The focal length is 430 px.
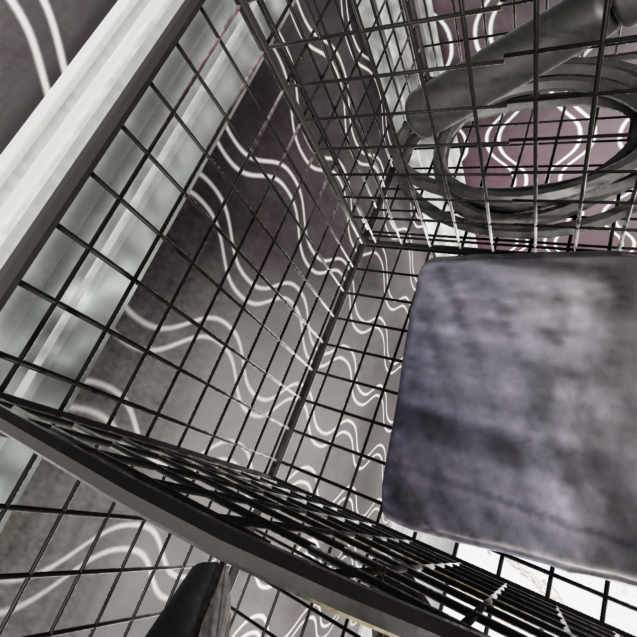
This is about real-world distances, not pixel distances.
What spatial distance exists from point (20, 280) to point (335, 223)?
19.5 cm

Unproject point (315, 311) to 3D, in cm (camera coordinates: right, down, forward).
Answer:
(-0.2, -0.4, 24.9)

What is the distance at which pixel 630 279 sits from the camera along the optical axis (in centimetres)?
13.4

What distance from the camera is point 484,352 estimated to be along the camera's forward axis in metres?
0.14

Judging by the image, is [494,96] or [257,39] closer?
[257,39]

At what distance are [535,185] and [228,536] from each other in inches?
5.35

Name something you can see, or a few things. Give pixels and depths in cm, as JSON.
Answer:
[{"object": "black wire basket", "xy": [303, 574], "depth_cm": 4.0}]

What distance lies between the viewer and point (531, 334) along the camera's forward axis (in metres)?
0.14

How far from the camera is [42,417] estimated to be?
0.08 metres

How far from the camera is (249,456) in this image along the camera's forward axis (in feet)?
0.70

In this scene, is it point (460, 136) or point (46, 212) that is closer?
point (46, 212)

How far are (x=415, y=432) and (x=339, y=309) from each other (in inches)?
2.77

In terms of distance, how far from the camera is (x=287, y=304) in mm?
158

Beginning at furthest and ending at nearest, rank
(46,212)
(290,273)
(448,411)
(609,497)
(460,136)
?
(460,136), (290,273), (448,411), (609,497), (46,212)

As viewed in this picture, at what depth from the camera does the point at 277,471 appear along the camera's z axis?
0.558ft

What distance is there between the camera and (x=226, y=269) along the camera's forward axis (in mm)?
181

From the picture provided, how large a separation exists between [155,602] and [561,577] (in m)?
0.15

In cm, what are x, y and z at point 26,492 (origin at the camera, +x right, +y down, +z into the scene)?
(-8.3, 4.9, 12.3)
